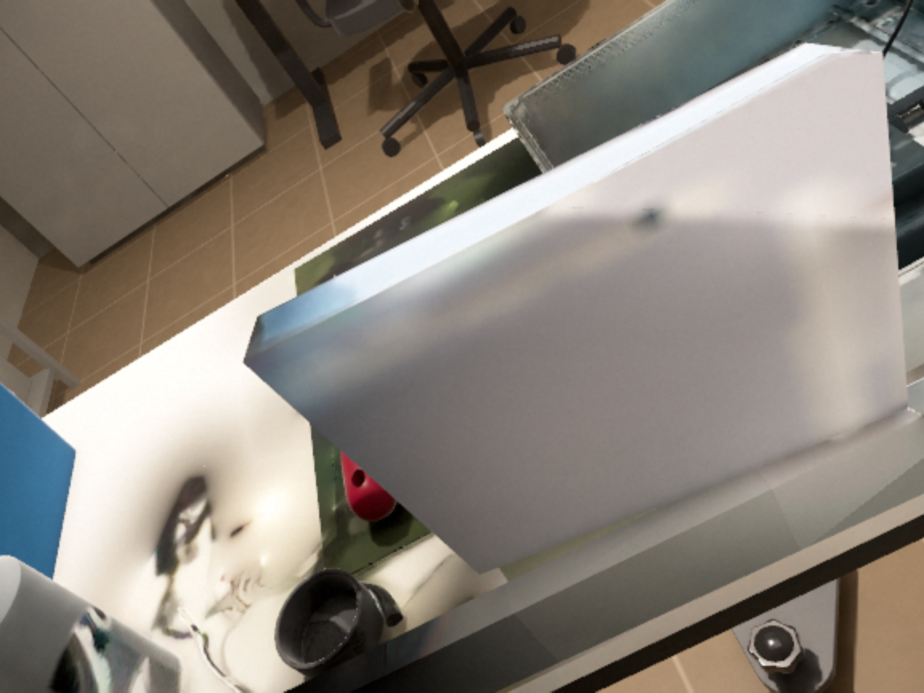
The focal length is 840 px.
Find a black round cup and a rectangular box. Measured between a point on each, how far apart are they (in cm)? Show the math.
Black round cup: at (318, 616), depth ≈ 46.9 cm
Rectangular box: at (753, 233), depth ≈ 23.7 cm
Difference in the image plane ≈ 23.7 cm
Depth difference = 46.9 - 23.7 = 23.2 cm
Distance = √(difference in the image plane² + depth difference²) = √(23.7² + 23.2²) = 33.2 cm
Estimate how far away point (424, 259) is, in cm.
23.5
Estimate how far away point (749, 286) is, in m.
0.25
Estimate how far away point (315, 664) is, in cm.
42.1
